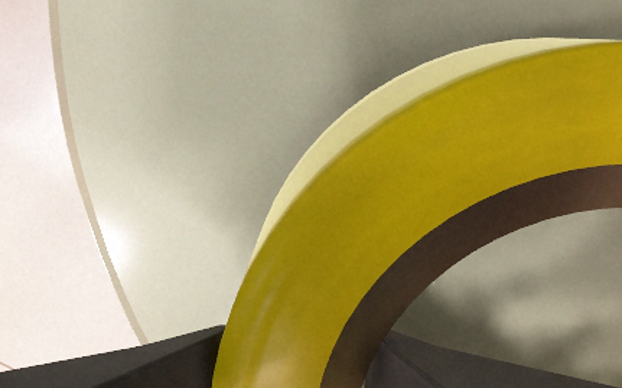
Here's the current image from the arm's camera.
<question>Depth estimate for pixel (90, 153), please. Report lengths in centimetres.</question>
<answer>14.4 cm</answer>
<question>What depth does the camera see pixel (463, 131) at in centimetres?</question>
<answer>8.2 cm</answer>
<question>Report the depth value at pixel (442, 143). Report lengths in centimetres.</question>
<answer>8.2 cm</answer>
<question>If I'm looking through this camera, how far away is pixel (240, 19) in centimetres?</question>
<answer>13.6 cm</answer>
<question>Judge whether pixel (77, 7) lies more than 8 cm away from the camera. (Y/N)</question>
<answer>Y</answer>
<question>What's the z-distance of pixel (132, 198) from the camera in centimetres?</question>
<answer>14.6 cm</answer>
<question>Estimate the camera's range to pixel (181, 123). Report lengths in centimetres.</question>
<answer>14.1 cm</answer>
